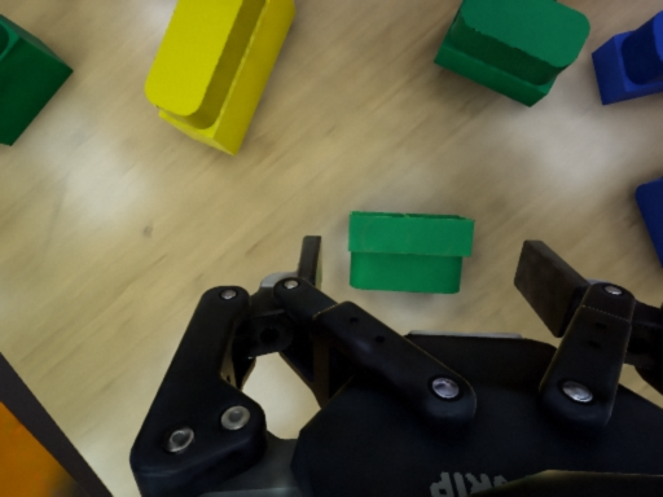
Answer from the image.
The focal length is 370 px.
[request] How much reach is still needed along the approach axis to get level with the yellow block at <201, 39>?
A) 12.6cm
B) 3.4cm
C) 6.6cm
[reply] B)
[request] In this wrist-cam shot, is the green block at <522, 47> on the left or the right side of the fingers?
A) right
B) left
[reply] A)
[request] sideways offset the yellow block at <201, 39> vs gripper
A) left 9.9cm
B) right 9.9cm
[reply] A)
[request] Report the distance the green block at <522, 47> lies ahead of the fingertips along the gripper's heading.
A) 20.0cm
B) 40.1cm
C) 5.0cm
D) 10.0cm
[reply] C)
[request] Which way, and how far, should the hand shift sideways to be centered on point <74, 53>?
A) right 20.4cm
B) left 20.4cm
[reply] B)
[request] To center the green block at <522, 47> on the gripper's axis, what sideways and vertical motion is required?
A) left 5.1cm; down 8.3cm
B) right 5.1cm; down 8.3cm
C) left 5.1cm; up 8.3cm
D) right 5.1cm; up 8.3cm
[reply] D)
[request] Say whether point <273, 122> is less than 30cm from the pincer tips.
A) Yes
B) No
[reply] A)
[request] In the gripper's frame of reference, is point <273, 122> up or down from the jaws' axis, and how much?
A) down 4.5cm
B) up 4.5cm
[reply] B)
